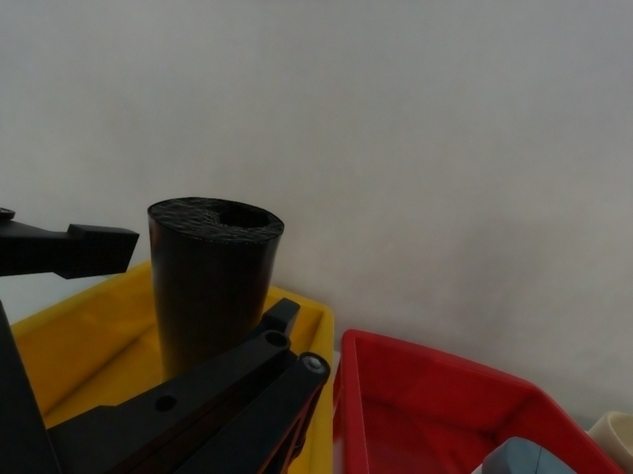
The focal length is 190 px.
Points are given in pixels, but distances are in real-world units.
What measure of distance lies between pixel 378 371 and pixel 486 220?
16.1 centimetres

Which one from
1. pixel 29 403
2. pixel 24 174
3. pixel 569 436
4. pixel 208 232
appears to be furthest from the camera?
pixel 24 174

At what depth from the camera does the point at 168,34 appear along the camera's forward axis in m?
0.146

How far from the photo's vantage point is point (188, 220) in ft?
0.214

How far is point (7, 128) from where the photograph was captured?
18.7 cm

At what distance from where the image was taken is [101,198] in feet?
0.656

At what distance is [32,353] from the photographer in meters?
0.104

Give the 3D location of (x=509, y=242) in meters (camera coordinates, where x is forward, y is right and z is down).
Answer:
(0.165, 0.168, 0.005)

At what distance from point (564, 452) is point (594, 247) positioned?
15.7 centimetres

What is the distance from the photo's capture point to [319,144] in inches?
6.22

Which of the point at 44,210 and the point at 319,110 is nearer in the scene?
the point at 319,110

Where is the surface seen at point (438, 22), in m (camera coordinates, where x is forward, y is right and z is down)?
(0.126, 0.081, -0.143)

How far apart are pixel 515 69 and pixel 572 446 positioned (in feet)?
0.870

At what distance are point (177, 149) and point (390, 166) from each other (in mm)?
190

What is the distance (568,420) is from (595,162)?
0.192 meters

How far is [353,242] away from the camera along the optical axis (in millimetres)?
182

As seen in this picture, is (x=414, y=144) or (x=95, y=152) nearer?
(x=414, y=144)

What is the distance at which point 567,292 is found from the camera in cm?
17.3

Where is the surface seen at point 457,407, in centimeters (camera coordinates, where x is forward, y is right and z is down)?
(17.3, 12.8, 15.6)

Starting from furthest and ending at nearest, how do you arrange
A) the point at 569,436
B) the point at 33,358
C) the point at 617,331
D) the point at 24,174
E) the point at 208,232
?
the point at 24,174 > the point at 617,331 > the point at 569,436 > the point at 33,358 > the point at 208,232

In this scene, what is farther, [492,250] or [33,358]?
[492,250]

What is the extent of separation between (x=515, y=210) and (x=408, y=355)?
0.150 meters

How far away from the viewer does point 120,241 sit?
0.076 meters
